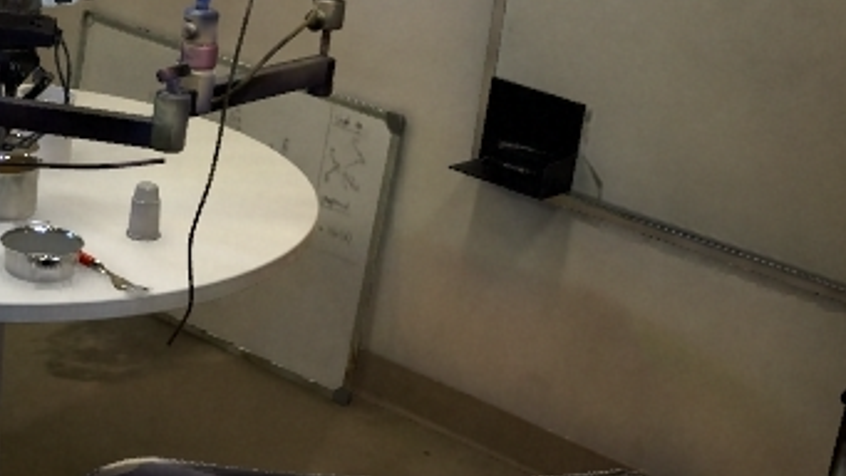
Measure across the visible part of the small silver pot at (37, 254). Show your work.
Real size: about 8.9 cm
Opposite edges: (3, 254), (78, 254)
Size in pixels = 78 - 3 = 75 px
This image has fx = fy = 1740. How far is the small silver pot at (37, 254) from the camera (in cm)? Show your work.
Depth = focal length * real size / size in pixels = 1740 * 8.9 / 75 = 206.5 cm
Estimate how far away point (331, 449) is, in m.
3.341
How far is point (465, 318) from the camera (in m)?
3.374
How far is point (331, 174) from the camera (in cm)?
348.7
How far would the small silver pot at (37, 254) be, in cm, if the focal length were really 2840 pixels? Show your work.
Depth = focal length * real size / size in pixels = 2840 * 8.9 / 75 = 337.0 cm
